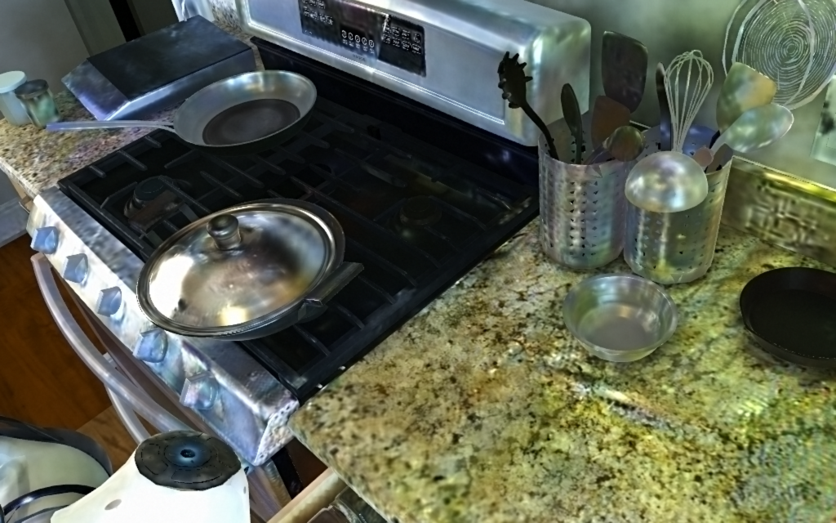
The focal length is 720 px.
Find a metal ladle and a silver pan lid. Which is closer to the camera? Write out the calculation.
Metal ladle: at (667, 172), depth ≈ 77.9 cm
Silver pan lid: at (259, 277), depth ≈ 90.0 cm
Comparison: 77.9 < 90.0
Answer: metal ladle
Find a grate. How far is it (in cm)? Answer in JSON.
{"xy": [433, 275], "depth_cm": 101.5}
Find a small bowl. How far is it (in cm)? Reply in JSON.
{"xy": [642, 315], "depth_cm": 93.0}
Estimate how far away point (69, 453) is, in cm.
54.2
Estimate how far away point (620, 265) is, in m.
1.019
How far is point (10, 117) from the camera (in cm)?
156.5
